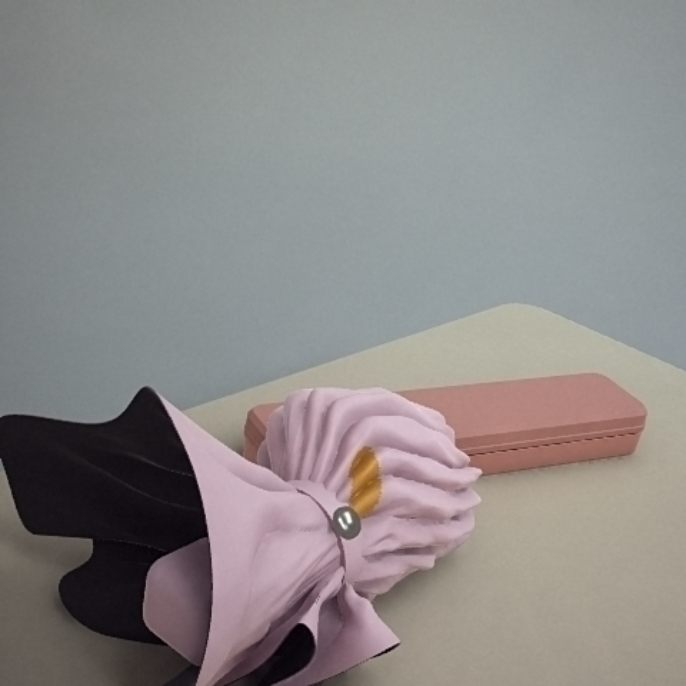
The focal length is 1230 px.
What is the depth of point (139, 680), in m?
0.408
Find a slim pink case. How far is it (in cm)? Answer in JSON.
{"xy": [553, 459], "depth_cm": 59.5}
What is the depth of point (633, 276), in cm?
106.0
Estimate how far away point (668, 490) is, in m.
0.597
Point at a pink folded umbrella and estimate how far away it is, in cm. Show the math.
Pixel: (370, 485)
Edges: (37, 535), (468, 535)
Apparent span = 468 - 37 = 431 px
Real span: about 15.9 cm
Depth = focal length * real span / apparent span = 1230 * 15.9 / 431 = 45.4 cm
